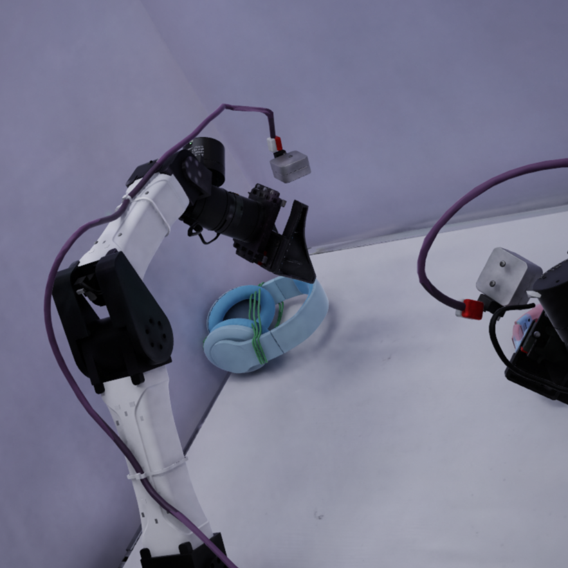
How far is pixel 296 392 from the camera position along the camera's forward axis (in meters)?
1.430

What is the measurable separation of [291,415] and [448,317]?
0.863 ft

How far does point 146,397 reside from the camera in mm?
1029

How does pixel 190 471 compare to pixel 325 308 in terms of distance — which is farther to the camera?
pixel 325 308

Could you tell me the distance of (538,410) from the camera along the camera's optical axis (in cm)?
116.9

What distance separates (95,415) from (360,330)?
54.9 centimetres

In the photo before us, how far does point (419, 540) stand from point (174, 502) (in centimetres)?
28.4

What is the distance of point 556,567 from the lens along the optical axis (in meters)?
0.990

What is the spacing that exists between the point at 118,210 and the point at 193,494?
32.4cm

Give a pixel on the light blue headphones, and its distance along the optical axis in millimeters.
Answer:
[228, 330], 1485 millimeters

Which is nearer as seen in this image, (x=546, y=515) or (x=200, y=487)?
(x=546, y=515)

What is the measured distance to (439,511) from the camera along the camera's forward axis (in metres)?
1.122

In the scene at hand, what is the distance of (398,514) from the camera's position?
45.22 inches

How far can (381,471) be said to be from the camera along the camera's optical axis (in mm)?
1218

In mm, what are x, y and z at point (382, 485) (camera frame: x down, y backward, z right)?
(246, -1198, 120)

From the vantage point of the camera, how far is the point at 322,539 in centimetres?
117.6

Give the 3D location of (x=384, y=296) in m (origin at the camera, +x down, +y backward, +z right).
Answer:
(0.020, -1.511, 0.155)

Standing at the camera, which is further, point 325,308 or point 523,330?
point 325,308
